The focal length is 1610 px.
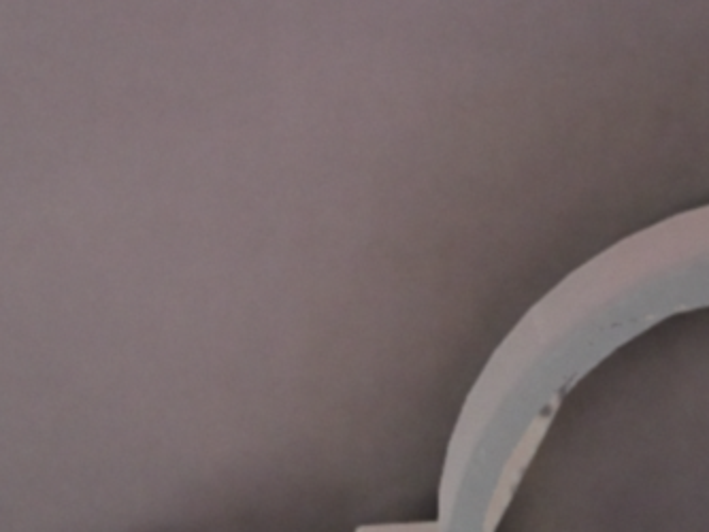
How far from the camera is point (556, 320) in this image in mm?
89

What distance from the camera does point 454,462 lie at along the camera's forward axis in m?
0.093

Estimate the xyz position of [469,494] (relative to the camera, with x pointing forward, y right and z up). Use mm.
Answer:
(89, 6, -13)

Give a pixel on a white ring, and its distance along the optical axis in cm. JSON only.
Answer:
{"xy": [620, 284], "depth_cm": 8.7}

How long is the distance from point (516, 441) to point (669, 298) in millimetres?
11

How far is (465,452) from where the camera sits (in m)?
0.091

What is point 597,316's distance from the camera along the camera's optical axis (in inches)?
3.38

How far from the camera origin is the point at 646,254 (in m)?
0.088

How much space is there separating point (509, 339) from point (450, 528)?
1.1 centimetres

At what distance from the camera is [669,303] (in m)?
0.085

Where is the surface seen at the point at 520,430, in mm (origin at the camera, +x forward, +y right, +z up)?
(88, 9, -9)

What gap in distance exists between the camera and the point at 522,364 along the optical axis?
8.9 centimetres

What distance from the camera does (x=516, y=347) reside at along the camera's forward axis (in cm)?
9.1
